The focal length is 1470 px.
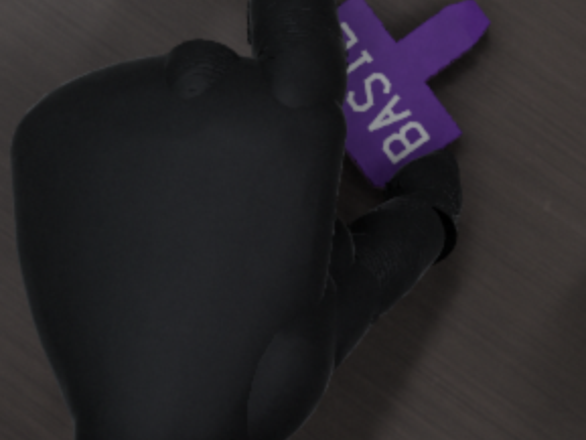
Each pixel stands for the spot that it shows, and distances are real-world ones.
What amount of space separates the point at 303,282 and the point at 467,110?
0.118 metres

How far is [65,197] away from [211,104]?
0.140 feet

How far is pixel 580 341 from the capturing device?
0.445 metres

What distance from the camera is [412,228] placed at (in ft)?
1.300

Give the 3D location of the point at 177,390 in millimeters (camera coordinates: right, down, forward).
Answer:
(-26, 39, 334)

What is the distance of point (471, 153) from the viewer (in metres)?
0.448

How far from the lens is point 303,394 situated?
0.352m

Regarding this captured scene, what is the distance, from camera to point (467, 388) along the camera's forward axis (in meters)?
0.445

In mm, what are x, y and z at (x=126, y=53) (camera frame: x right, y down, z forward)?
(-51, -51, 451)

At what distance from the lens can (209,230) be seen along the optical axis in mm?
347

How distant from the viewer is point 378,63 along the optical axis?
439 mm

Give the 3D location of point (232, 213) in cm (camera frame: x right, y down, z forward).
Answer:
(-1.4, -0.1, 34.7)

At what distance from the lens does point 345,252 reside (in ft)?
1.235

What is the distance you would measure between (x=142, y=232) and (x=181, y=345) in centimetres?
3.0

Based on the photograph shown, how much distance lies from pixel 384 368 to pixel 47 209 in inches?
5.10

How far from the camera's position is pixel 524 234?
447 mm

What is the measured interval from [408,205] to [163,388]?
0.333 feet
